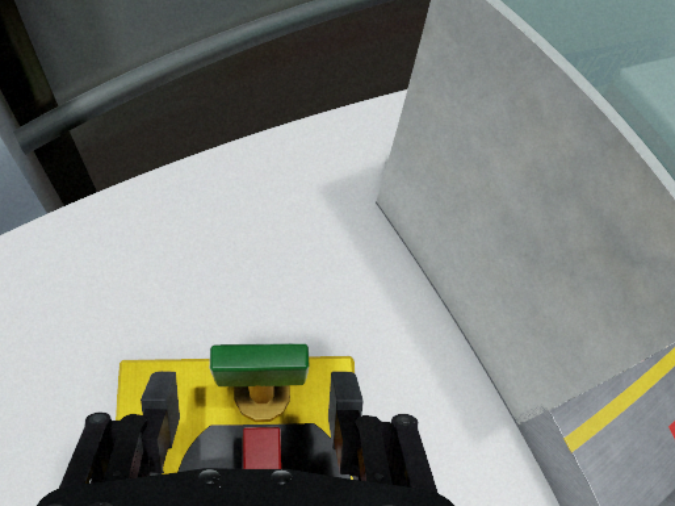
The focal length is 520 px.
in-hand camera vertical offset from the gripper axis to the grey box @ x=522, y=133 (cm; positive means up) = 8.6
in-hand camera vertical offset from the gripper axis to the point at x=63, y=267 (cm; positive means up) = 0.6
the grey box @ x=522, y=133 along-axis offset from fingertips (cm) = 3.5
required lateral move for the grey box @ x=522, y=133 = right
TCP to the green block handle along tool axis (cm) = 3.6
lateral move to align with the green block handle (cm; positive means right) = 0.2
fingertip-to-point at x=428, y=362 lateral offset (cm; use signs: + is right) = 8.8
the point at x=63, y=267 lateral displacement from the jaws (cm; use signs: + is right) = -11.5
